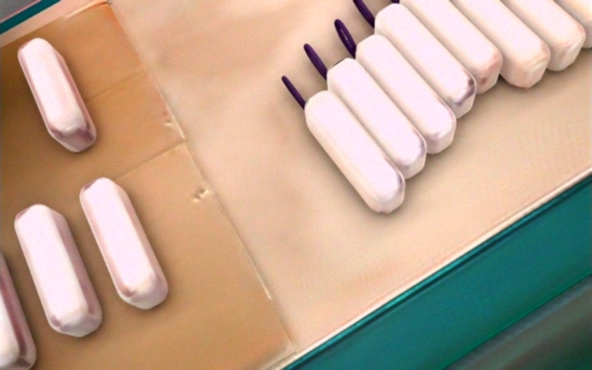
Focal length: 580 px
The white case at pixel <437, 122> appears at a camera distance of 43.6 centimetres.
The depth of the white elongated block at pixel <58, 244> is 44.2 centimetres.
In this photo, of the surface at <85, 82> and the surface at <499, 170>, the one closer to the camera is the surface at <499, 170>.
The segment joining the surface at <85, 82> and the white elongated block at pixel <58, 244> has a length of 16.4 centimetres.
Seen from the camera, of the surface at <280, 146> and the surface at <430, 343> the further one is the surface at <280, 146>.
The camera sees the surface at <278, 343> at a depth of 42.8 centimetres.
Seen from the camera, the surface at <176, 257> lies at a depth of 46.0 centimetres.
